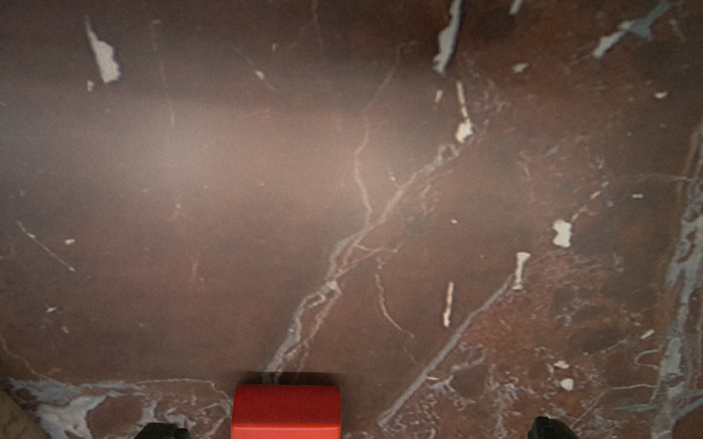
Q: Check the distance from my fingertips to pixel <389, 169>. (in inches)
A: 2.9 inches.
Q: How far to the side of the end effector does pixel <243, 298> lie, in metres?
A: Left: 0.030 metres.
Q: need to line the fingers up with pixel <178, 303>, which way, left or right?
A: Left.
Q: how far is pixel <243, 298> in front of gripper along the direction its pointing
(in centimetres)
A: 7.0 centimetres.
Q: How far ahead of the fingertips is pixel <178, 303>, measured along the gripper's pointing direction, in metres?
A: 0.069 metres.
